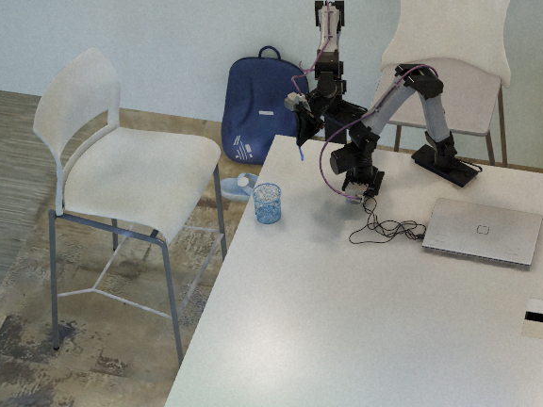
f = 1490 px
How far into the scene is the silver laptop at (x=469, y=225), counting from the camera? Report lengths in meters. Return JSON.
Answer: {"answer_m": 4.47}
If you stretched a string from the white chair at (x=92, y=183) straight to the silver laptop at (x=469, y=225), how long would it be? Report lengths in meters. Return JSON.
Answer: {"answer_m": 1.46}
Relative to the camera, is the white chair at (x=92, y=183) nearer than the blue mesh cup at (x=272, y=212)? Return JSON.
Answer: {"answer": false}
What's the distance from my viewpoint to the spot at pixel (x=85, y=391)? Report lengths in meters. Return JSON.
Answer: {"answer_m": 5.47}
If I'm looking through this camera, how far away is the spot at pixel (x=409, y=85)? Report lengths in meters. Return JSON.
Answer: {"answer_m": 4.32}
Could you estimate how far the spot at pixel (x=23, y=283) is from the camera? Report lengths in meters. Return JSON.
Answer: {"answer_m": 5.89}
From the viewpoint of this shot, is the spot at pixel (x=182, y=259) under 7 m away? Return JSON.
Answer: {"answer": true}
Depth estimate for the spot at pixel (x=452, y=182), please. Report lengths in meters. Return JSON.
Answer: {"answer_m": 4.65}
